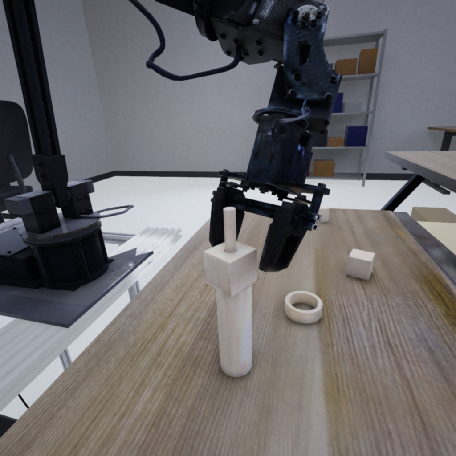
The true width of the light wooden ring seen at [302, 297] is 41 mm.
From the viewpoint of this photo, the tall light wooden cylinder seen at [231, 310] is 215 mm away.
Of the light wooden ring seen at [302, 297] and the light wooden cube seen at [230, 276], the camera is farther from the light wooden ring.
